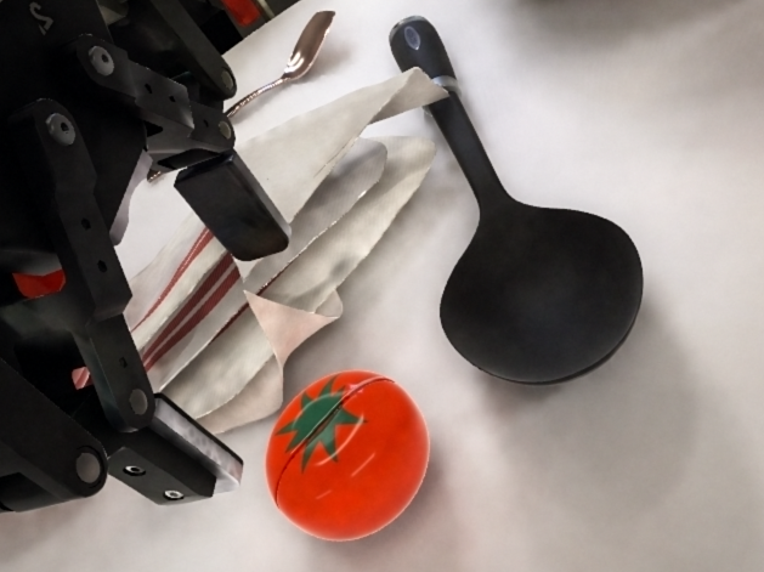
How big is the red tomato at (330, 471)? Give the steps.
Actual size ≈ 5.8 cm
Edge pixels: (286, 517), (408, 394)
Size in pixels = √((408 − 286)² + (517 − 394)²) = 173 px
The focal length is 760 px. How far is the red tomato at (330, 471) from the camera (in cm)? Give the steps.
Depth = focal length × actual size / size in pixels = 760 × 5.8 / 173 = 25.5 cm
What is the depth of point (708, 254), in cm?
28.4
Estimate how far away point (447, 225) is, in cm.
35.9
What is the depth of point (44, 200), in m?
0.149
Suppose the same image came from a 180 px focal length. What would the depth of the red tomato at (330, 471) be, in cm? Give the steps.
Depth = focal length × actual size / size in pixels = 180 × 5.8 / 173 = 6.0 cm
